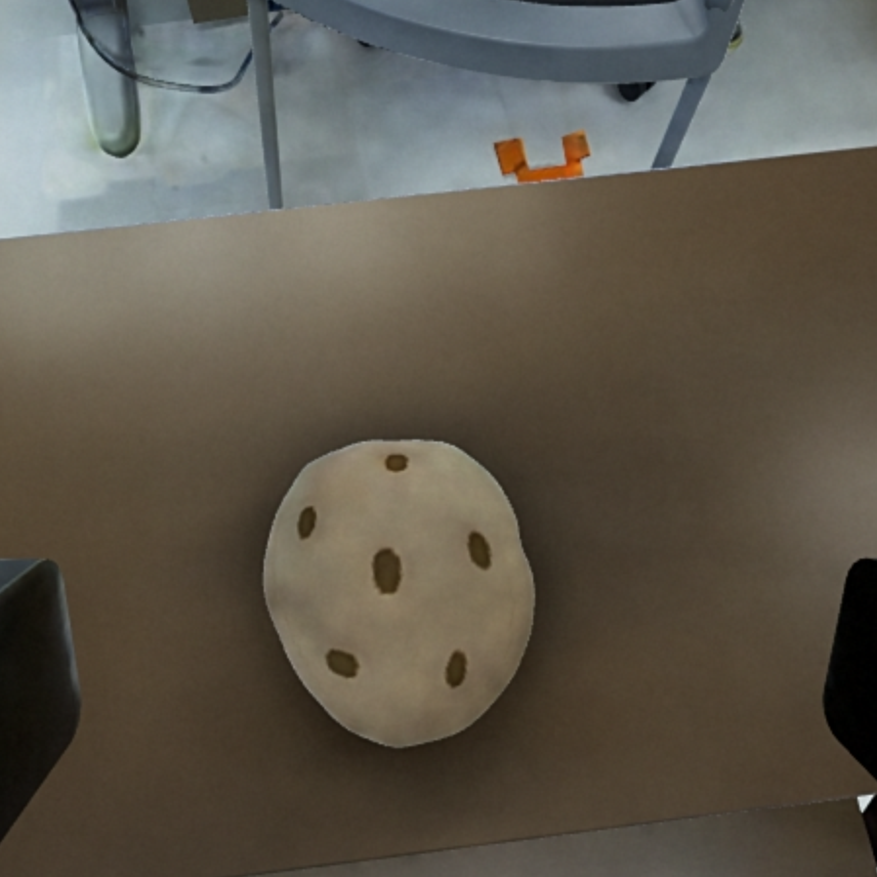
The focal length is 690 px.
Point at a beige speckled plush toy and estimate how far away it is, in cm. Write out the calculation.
Location: (415, 633)
Opposite edges: (352, 445), (449, 736)
Span in the image = sqrt((449 - 352)^2 + (736 - 445)^2) = 307 px
Physical span: about 5.2 cm
Depth = focal length * physical span / span in the image = 690 * 5.2 / 307 = 11.7 cm
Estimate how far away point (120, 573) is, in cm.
14.6
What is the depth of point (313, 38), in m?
1.241
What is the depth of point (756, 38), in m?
1.247
